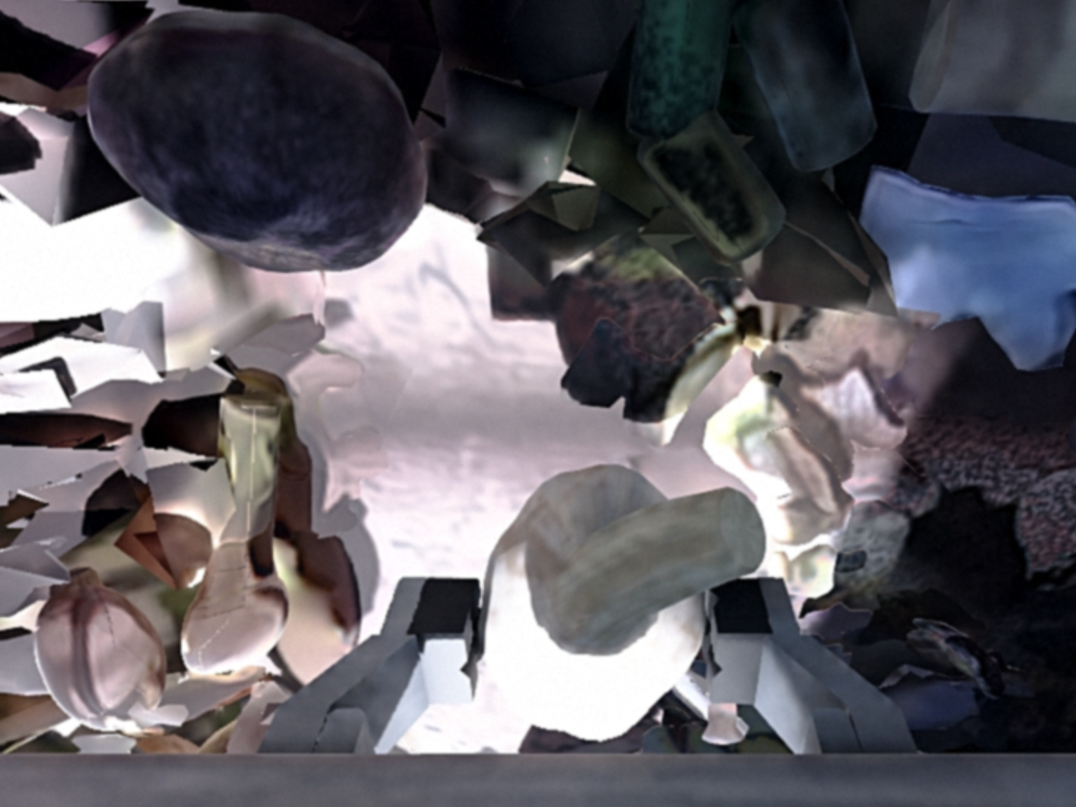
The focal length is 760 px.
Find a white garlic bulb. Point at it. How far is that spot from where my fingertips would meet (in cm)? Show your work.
Where the fingertips would meet: at (592, 600), depth ≈ 15.1 cm
White garlic bulb: at (557, 617), depth ≈ 12.4 cm
Forward = object depth − fingertip depth = 12.4 − 15.1 = -2.7 cm
Right of the fingertips ≈ -0.5 cm
Down from the fingertips ≈ -0.2 cm
Total distance = √(forward² + right² + down²) = √((-2.7)² + (-0.5)² + (-0.2)²) = 2.8 cm
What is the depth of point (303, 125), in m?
0.107
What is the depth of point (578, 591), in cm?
11.5
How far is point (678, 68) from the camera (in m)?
0.131
